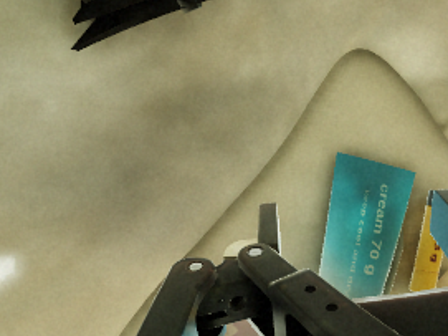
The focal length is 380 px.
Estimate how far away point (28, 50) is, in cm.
6.1
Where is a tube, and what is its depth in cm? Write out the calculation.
Pixel: (372, 196)
Edge pixels: (327, 221), (398, 239)
Size in pixels = sqrt((398 - 327)^2 + (239 - 221)^2) = 73 px
Actual size ≈ 4.2 cm
Depth = focal length * actual size / size in pixels = 380 * 4.2 / 73 = 21.9 cm
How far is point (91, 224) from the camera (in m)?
0.114
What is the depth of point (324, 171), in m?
0.226
